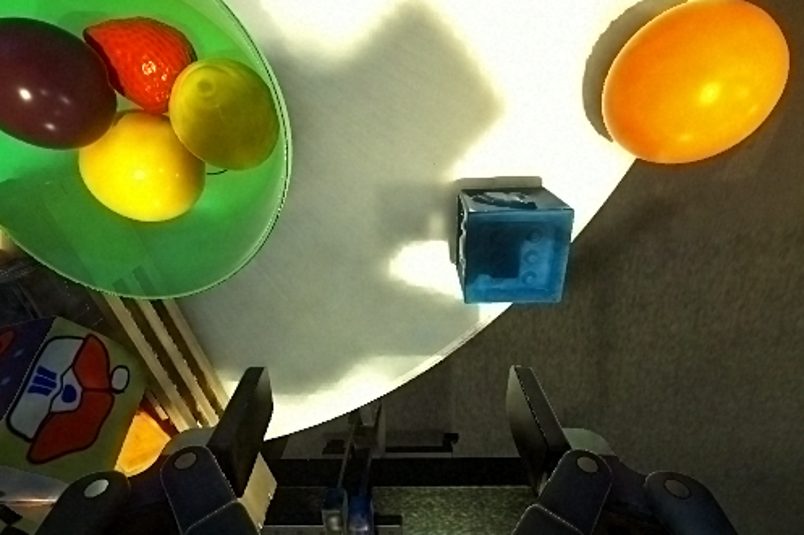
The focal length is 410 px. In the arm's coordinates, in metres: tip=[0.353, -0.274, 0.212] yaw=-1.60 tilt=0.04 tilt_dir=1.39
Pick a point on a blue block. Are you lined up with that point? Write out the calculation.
Blue block: pixel (508, 256)
Spot straight below the gripper: (400, 244)
Gap right in the image ≈ 0.062 m
Gap up in the image ≈ 0.014 m, after correcting for the viewing angle (in raw pixels, the point is below the landing spot)
Image right, in the arm's axes = (cos(yaw), sin(yaw)) = (cos(-1.60), sin(-1.60)) = (-0.029, -1.000)
Image up, in the arm's axes = (-sin(yaw), cos(yaw)) = (1.000, -0.029)
Move = gap right × image right + gap up × image up = 0.062 × (-0.029, -1.000) + 0.014 × (1.000, -0.029) = (0.012, -0.062) m
Goal = tip + move = (0.353, -0.274) + (0.012, -0.062) = (0.365, -0.336) m
Length of the move = √(0.012² + (-0.062)²) = 0.063 m
Lined up (within 0.02 m)? 0.063 ≥ 0.02, so no
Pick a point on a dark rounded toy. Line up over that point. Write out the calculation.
Dark rounded toy: pixel (31, 105)
Spot straight below the gripper: (400, 244)
Gap right in the image ≈ -0.147 m
Gap up in the image ≈ 0.091 m
Image right, in the arm's axes = (cos(yaw), sin(yaw)) = (cos(-1.60), sin(-1.60)) = (-0.029, -1.000)
Image up, in the arm's axes = (-sin(yaw), cos(yaw)) = (1.000, -0.029)
Move = gap right × image right + gap up × image up = -0.147 × (-0.029, -1.000) + 0.091 × (1.000, -0.029) = (0.095, 0.144) m
Goal = tip + move = (0.353, -0.274) + (0.095, 0.144) = (0.448, -0.130) m
Length of the move = √(0.095² + 0.144²) = 0.173 m
Already lined up (within 0.02 m)? 0.173 ≥ 0.02, so no
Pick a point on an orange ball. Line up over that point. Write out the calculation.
Orange ball: pixel (662, 117)
Spot straight below the gripper: (400, 244)
Gap right in the image ≈ 0.119 m
Gap up in the image ≈ 0.085 m
Image right, in the arm's axes = (cos(yaw), sin(yaw)) = (cos(-1.60), sin(-1.60)) = (-0.029, -1.000)
Image up, in the arm's axes = (-sin(yaw), cos(yaw)) = (1.000, -0.029)
Move = gap right × image right + gap up × image up = 0.119 × (-0.029, -1.000) + 0.085 × (1.000, -0.029) = (0.082, -0.121) m
Goal = tip + move = (0.353, -0.274) + (0.082, -0.121) = (0.435, -0.395) m
Length of the move = √(0.082² + (-0.121)²) = 0.146 m
Already lined up (within 0.02 m)? 0.146 ≥ 0.02, so no
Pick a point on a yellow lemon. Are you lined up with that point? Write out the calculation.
Yellow lemon: pixel (236, 101)
Spot straight below the gripper: (400, 244)
Gap right in the image ≈ -0.074 m
Gap up in the image ≈ 0.092 m
Image right, in the arm's axes = (cos(yaw), sin(yaw)) = (cos(-1.60), sin(-1.60)) = (-0.029, -1.000)
Image up, in the arm's axes = (-sin(yaw), cos(yaw)) = (1.000, -0.029)
Move = gap right × image right + gap up × image up = -0.074 × (-0.029, -1.000) + 0.092 × (1.000, -0.029) = (0.094, 0.071) m
Goal = tip + move = (0.353, -0.274) + (0.094, 0.071) = (0.447, -0.203) m
Length of the move = √(0.094² + 0.071²) = 0.118 m
Lined up (within 0.02 m)? 0.118 ≥ 0.02, so no
